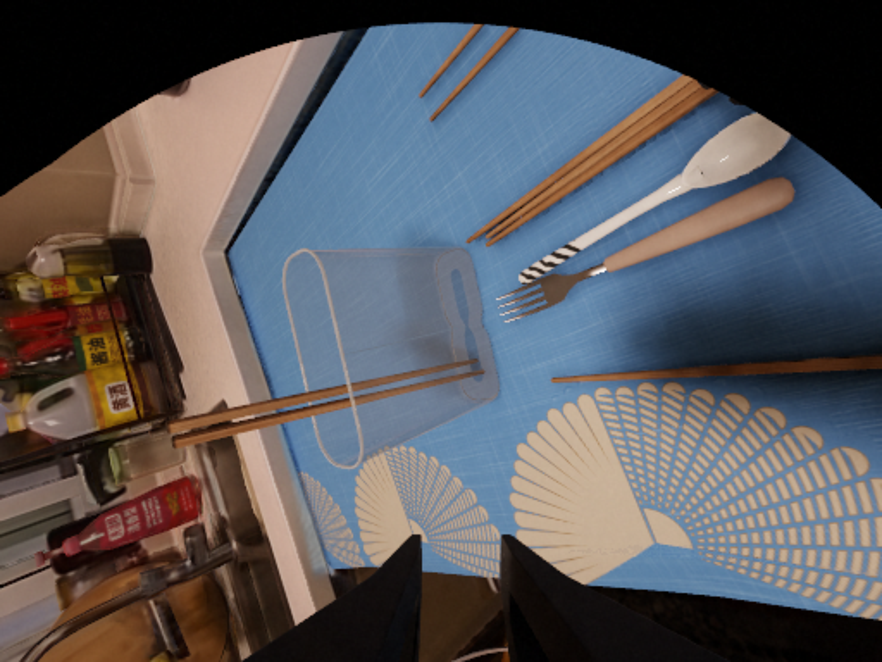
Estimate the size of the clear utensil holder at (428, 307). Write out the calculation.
Actual size ≈ 13.3 cm
Edge pixels: (371, 248), (414, 437)
Size in the image = sqrt((414 - 371)^2 + (437 - 248)^2) = 194 px
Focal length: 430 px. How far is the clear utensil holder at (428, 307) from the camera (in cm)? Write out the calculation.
Distance from the camera = focal length * actual size / size in the image = 430 * 13.3 / 194 = 29.5 cm
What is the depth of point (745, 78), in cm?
1.4
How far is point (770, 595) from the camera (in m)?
0.260
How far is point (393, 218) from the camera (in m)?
0.428
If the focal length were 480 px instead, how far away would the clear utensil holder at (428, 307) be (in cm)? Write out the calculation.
Distance from the camera = focal length * actual size / size in the image = 480 * 13.3 / 194 = 32.9 cm
